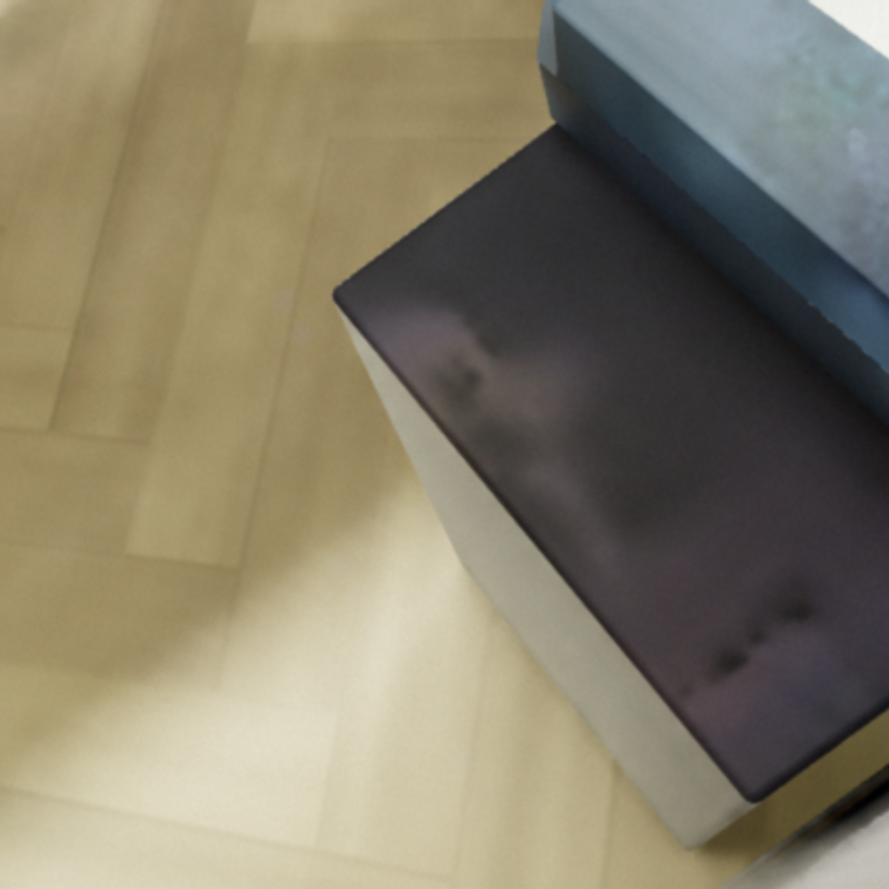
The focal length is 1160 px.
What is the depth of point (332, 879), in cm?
75.9
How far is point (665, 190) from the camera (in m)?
0.40
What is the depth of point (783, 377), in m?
0.39
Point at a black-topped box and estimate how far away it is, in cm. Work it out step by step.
Position in the image: (619, 359)
Opposite edges: (453, 200), (865, 726)
Size in the image = √((865 - 453)² + (726 - 200)²) = 668 px
Real size ≈ 23.3 cm
Depth = focal length · real size / size in the image = 1160 · 23.3 / 668 = 40.5 cm
